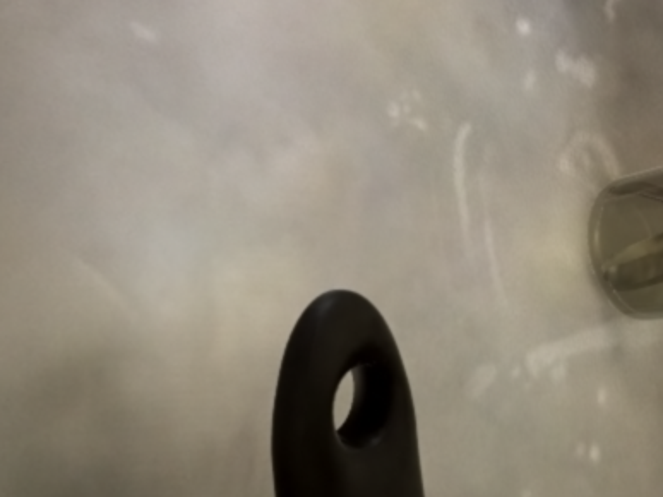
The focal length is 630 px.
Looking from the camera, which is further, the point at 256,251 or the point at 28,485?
the point at 256,251

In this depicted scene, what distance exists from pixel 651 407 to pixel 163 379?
268 millimetres

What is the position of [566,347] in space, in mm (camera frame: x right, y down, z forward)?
(115, 48, 304)

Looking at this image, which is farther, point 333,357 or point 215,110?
point 215,110

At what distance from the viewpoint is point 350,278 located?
0.242 meters

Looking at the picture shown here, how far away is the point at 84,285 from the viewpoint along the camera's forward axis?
0.190m

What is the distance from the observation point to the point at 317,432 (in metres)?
0.115

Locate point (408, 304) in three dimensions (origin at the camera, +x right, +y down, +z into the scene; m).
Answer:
(0.031, 0.023, 0.255)

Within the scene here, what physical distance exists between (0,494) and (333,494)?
106 millimetres

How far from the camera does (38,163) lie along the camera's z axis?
0.618ft

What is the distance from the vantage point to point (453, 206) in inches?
10.90

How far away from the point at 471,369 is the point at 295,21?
0.522 ft

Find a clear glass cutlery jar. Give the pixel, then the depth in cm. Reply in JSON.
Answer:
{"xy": [646, 225], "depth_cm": 29.2}

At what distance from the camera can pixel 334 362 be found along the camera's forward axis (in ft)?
0.383

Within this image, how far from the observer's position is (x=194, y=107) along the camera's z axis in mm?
218

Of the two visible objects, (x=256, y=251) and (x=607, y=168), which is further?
(x=607, y=168)

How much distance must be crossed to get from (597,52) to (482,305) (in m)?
0.179

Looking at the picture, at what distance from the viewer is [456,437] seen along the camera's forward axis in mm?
259
